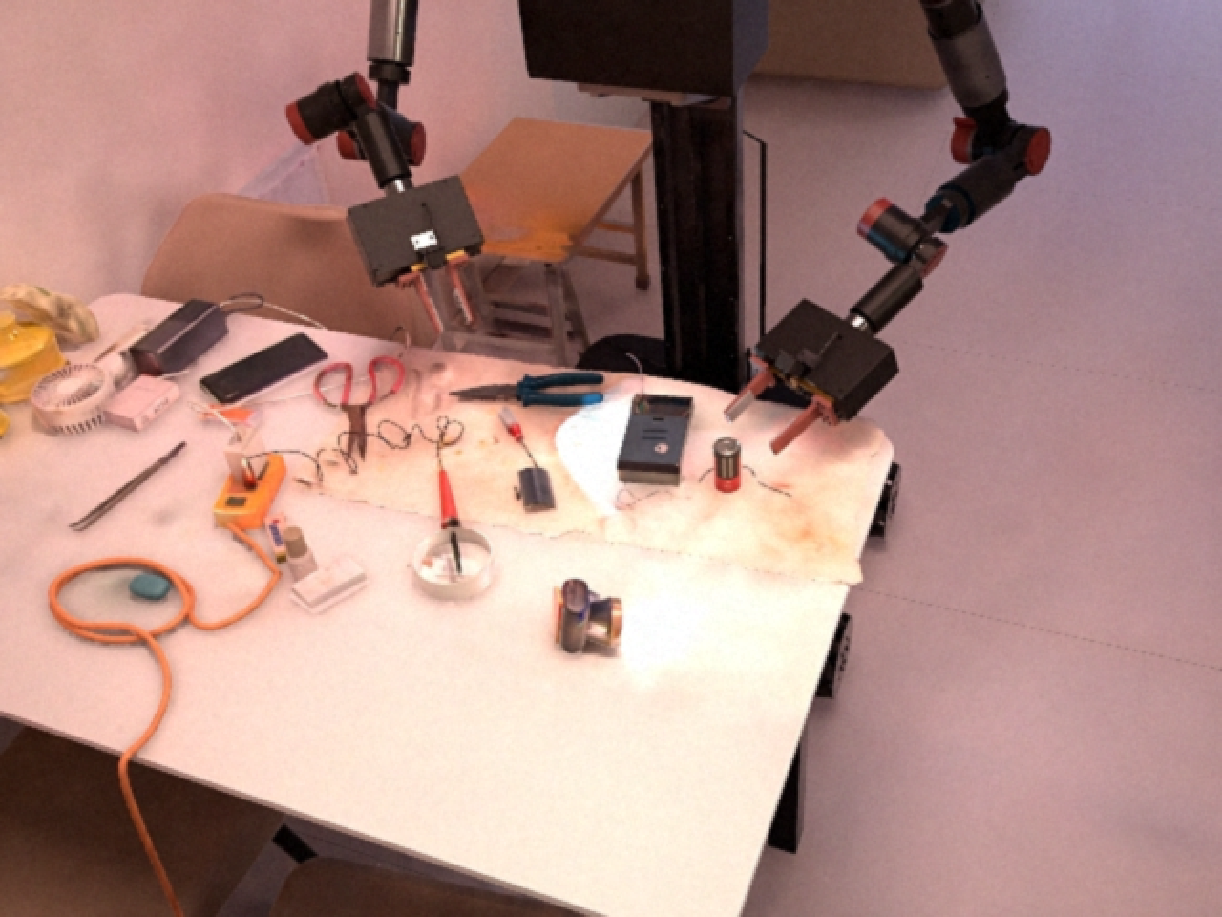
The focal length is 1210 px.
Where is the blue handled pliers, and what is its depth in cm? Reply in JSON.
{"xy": [497, 390], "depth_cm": 154.2}
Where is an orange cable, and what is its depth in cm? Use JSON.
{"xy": [71, 623], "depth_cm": 130.2}
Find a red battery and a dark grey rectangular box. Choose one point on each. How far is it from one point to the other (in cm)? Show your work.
Red battery: at (724, 453), depth ≈ 135.7 cm
Dark grey rectangular box: at (663, 426), depth ≈ 143.6 cm
Gap across the image ≈ 7.3 cm
Depth gap = 143.6 - 135.7 = 7.9 cm
Distance = √(gap across the image² + depth gap²) = √(7.3² + 7.9²) = 10.8 cm
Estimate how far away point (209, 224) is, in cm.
185.8
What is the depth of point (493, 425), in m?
1.517
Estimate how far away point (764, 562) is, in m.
1.305
